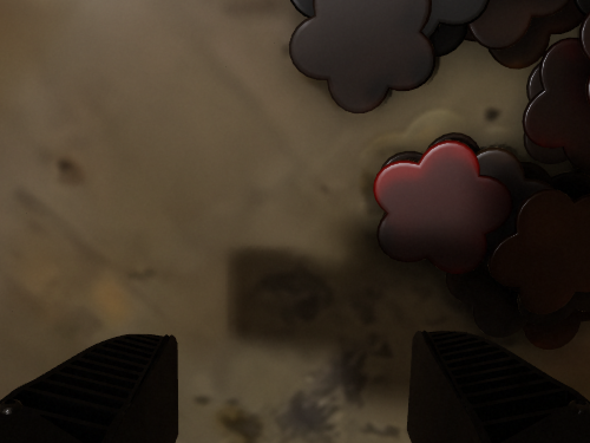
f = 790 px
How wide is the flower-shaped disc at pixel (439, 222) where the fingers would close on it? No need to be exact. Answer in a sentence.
From the image, the width of the flower-shaped disc at pixel (439, 222) is estimated at 4 cm.
